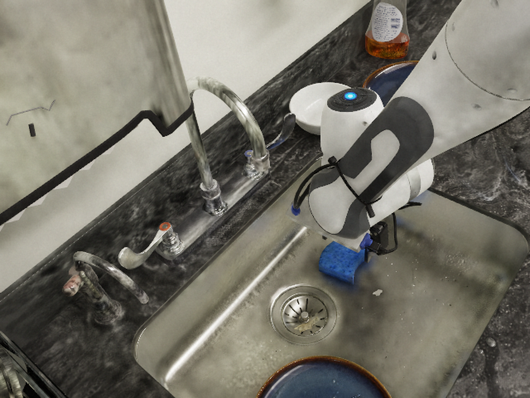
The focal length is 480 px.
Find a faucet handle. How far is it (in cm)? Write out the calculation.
Position in the image: (289, 123)
Endpoints: (272, 149), (294, 114)
Span in pixels = sqrt((294 - 272)^2 + (149 - 114)^2) = 41 px
True span ≈ 7.4 cm
Depth = focal length * true span / span in pixels = 480 * 7.4 / 41 = 86.6 cm
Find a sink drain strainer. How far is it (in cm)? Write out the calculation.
Position in the image: (296, 319)
Endpoints: (282, 316), (327, 316)
Span in pixels = 327 - 282 = 45 px
True span ≈ 8.0 cm
Depth = focal length * true span / span in pixels = 480 * 8.0 / 45 = 85.3 cm
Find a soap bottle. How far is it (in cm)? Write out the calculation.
Position in the image: (388, 20)
Endpoints: (367, 29), (407, 29)
Span in pixels = 407 - 367 = 40 px
True span ≈ 9.0 cm
Depth = focal length * true span / span in pixels = 480 * 9.0 / 40 = 108.0 cm
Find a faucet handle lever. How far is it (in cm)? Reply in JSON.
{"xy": [129, 258], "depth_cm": 69.7}
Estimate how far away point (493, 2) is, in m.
0.370
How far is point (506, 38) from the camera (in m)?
0.372
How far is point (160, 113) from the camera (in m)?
0.480
